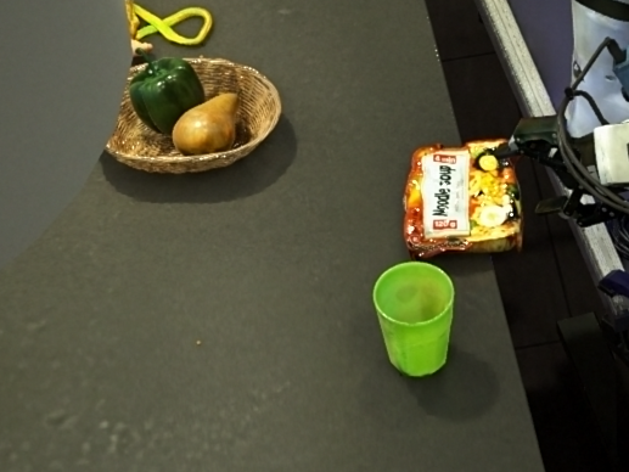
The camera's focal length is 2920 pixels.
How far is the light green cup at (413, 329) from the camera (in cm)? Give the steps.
Physical size ~ 12.8 cm
Edge pixels: (413, 261), (413, 375)
Size in the image = 375 - 261 = 114 px
Depth = focal length * physical size / size in the image = 2920 * 12.8 / 114 = 327.9 cm
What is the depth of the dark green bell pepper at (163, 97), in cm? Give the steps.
Physical size ~ 9.0 cm
Edge pixels: (155, 132), (174, 58)
Size in the image = sqrt((174 - 155)**2 + (132 - 58)**2) = 76 px
Depth = focal length * physical size / size in the image = 2920 * 9.0 / 76 = 345.8 cm
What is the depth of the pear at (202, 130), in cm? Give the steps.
Physical size ~ 7.6 cm
Edge pixels: (172, 141), (234, 119)
Size in the image = sqrt((234 - 172)**2 + (141 - 119)**2) = 66 px
Depth = focal length * physical size / size in the image = 2920 * 7.6 / 66 = 336.2 cm
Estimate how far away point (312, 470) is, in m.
3.141
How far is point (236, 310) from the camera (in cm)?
328.3
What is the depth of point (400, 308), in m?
3.212
